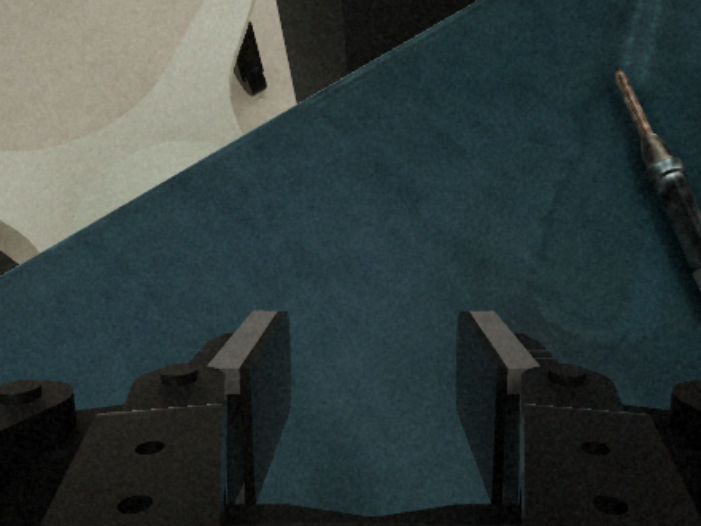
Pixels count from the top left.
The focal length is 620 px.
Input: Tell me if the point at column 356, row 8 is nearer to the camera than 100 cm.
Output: yes
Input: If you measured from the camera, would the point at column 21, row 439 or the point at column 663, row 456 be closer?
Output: Should be the point at column 663, row 456.
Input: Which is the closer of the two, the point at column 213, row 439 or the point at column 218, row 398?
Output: Should be the point at column 213, row 439.
